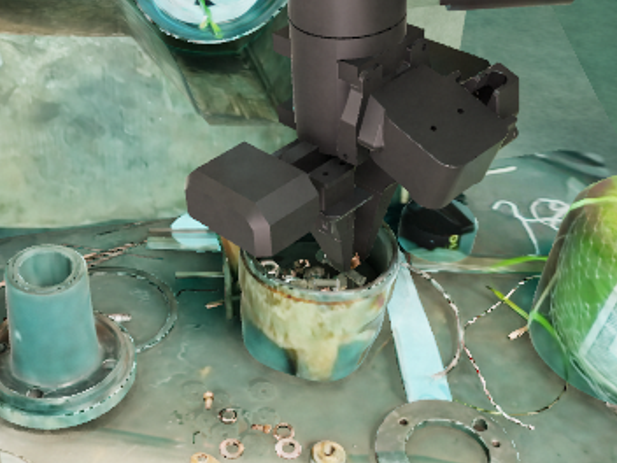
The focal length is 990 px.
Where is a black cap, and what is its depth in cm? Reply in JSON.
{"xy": [453, 239], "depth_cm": 67.9}
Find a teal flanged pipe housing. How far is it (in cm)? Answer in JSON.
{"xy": [74, 348], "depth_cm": 55.5}
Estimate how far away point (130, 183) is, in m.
0.693
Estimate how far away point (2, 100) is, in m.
0.635
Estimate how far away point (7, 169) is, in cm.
66.4
